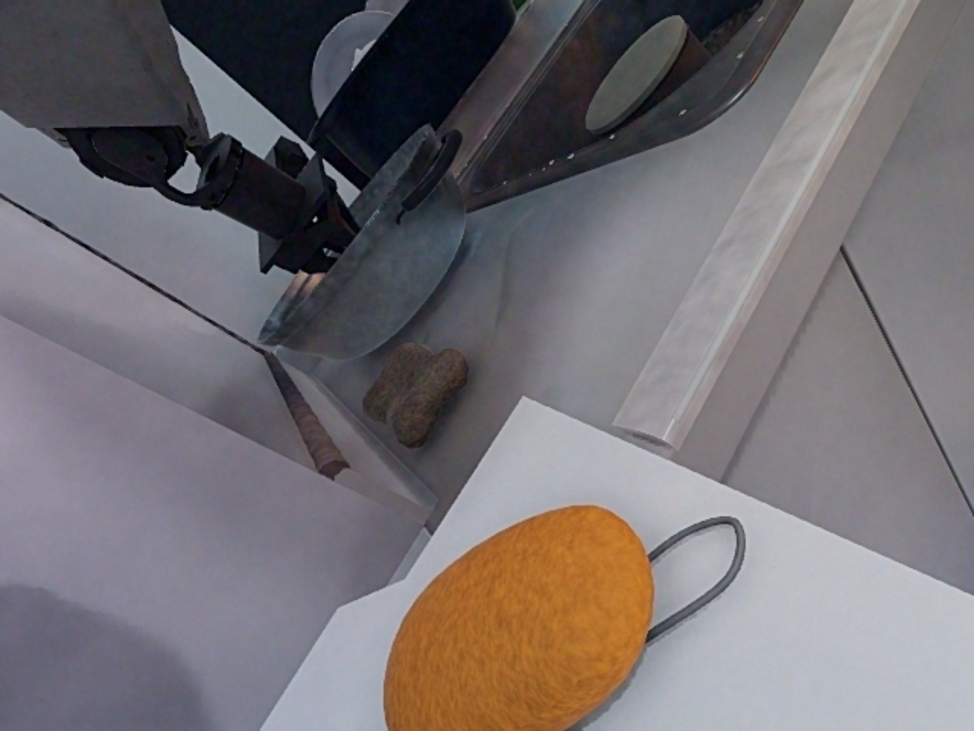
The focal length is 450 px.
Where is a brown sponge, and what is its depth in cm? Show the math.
Position in the image: (399, 404)
Edges: (389, 426), (441, 350)
Size in the image = sqrt((441 - 389)**2 + (426 - 350)**2) = 92 px
Actual size ~ 5.8 cm
Distance from the camera = focal length * actual size / size in the image = 450 * 5.8 / 92 = 28.4 cm
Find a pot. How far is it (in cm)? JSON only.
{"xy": [337, 322], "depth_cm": 38.4}
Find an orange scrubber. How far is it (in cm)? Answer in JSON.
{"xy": [577, 580], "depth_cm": 10.3}
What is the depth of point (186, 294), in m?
0.557
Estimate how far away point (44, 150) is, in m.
0.481
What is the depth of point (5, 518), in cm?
15.4
